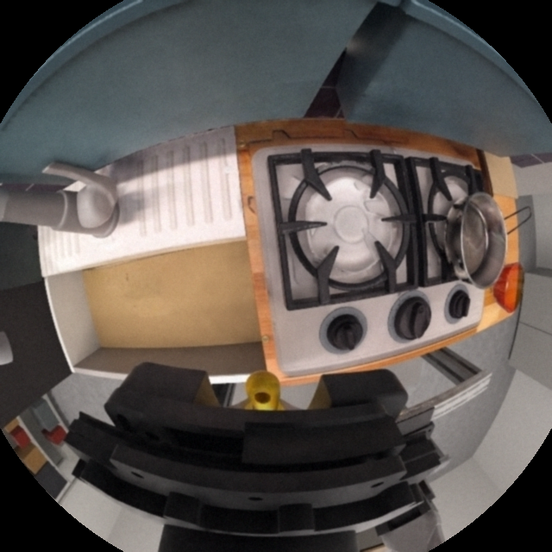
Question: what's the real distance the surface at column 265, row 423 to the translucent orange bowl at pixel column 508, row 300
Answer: 0.412 metres.

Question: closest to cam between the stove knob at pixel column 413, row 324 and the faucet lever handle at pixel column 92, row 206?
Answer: The faucet lever handle.

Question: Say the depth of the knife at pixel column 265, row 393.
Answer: 0.127 metres.

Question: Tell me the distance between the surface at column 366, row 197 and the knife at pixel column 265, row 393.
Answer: 0.184 metres.

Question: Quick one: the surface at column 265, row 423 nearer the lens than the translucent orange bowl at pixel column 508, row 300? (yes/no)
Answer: Yes.

